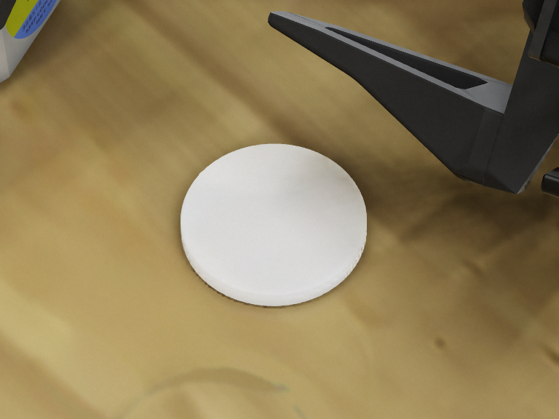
Question: Guess how far the white lid at x=306, y=241 is from the lens.
Answer: Somewhere near 638 millimeters.

Question: Determine whether point x=552, y=108 or point x=135, y=280 is closer to the camera.
Answer: point x=552, y=108

Question: How far is point x=159, y=252 from me, looking through this camera?
Answer: 644 millimeters, roughly.

Question: need distance point x=494, y=337 to the white lid at x=306, y=241
Answer: roughly 61 millimeters

